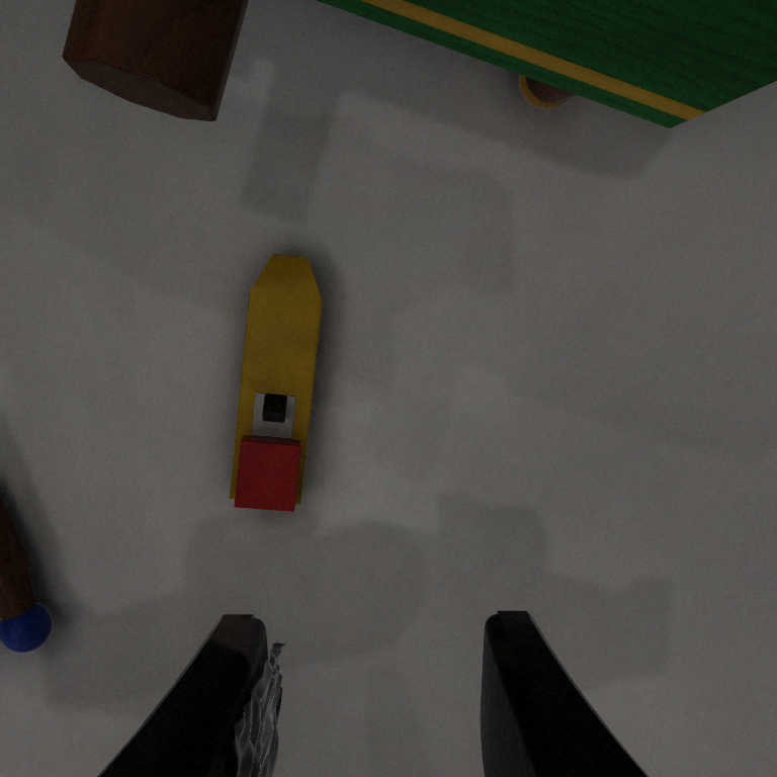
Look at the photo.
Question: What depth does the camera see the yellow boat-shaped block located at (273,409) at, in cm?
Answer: About 16.3 centimetres.

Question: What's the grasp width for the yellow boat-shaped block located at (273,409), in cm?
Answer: Roughly 1.6 centimetres.

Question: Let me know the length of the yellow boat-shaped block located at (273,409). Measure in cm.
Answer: Best guess, 5.6 centimetres.

